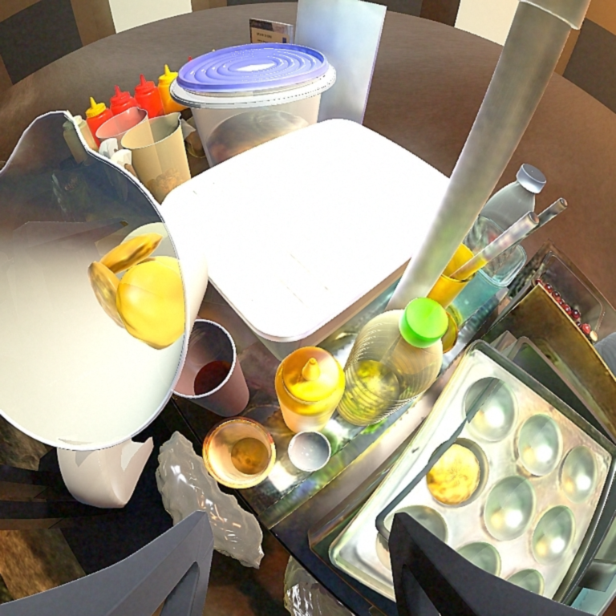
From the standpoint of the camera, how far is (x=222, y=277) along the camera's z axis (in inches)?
13.03

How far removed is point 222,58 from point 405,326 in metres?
0.581

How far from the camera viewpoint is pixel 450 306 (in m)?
0.438

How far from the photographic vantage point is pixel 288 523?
32.8 centimetres

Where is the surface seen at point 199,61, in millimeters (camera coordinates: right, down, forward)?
(-203, -461, 449)

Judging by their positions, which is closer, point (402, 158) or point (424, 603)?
point (424, 603)

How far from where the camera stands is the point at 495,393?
0.917 feet

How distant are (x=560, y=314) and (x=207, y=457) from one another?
1.402ft

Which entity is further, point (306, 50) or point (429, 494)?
point (306, 50)

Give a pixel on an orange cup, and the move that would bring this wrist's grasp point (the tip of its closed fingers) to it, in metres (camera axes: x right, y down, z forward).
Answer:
(243, 459), offset (-0.075, 0.120, 0.274)

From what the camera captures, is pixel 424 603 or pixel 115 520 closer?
pixel 424 603

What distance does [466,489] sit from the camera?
0.732ft

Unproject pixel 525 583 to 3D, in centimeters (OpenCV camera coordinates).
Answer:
(21.4, 27.1, 17.6)

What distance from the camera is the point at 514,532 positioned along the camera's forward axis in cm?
20.2

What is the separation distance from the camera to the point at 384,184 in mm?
423

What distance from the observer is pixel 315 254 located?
0.356 metres

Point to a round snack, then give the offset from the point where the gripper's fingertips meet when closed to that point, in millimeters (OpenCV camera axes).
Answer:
[459, 479], offset (133, 86, 154)

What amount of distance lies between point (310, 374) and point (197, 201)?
29.5 centimetres

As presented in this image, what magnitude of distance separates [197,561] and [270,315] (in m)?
0.264
